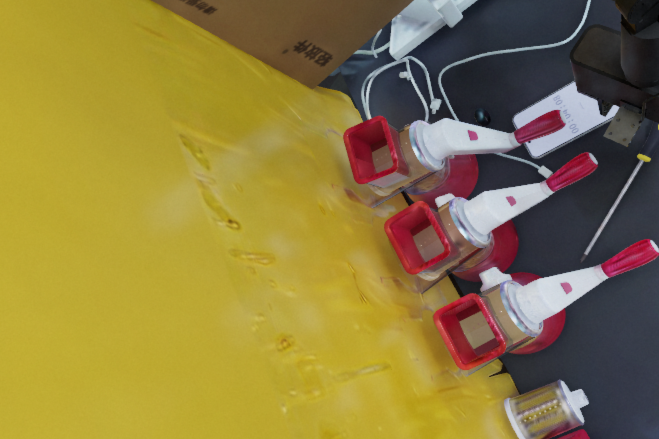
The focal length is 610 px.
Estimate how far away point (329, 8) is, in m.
0.771
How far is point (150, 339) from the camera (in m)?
0.355
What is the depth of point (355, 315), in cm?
60.2
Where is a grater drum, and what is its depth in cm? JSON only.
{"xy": [525, 416], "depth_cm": 77.0}
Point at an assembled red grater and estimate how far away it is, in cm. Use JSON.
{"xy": [519, 323], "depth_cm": 66.4}
